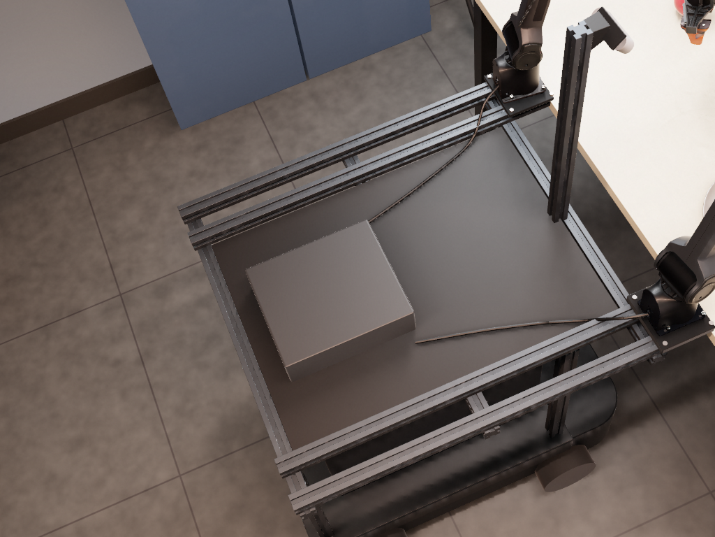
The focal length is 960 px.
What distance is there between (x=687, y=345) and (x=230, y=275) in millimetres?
1296

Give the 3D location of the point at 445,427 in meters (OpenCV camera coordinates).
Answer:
(0.157, 0.282, 1.705)

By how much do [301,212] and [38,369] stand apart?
3.776 feet

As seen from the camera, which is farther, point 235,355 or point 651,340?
point 235,355

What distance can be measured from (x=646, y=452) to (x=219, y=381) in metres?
1.14

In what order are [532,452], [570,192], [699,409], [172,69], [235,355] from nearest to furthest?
[570,192] → [532,452] → [699,409] → [235,355] → [172,69]

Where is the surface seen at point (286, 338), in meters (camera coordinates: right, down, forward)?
(-0.131, 0.129, 1.778)

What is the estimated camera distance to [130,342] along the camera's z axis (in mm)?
2738

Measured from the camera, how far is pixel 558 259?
1874 mm

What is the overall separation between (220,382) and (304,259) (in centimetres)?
89.5

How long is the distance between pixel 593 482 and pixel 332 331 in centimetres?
97.9

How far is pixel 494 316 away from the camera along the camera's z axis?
1.83 meters

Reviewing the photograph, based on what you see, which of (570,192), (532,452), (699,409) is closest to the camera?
(570,192)

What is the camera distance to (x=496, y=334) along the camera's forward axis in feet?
5.94

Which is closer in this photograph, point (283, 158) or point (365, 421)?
point (365, 421)

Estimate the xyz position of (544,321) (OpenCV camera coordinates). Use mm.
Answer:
(353, 100, 1813)

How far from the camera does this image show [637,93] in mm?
2041

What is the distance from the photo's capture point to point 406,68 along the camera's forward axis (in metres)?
3.13

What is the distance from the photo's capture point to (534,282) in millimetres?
1855

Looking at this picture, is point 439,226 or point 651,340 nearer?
point 651,340

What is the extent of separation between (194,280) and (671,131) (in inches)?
56.61

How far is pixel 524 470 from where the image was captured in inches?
91.00

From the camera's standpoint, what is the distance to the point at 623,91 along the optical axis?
204.7 centimetres
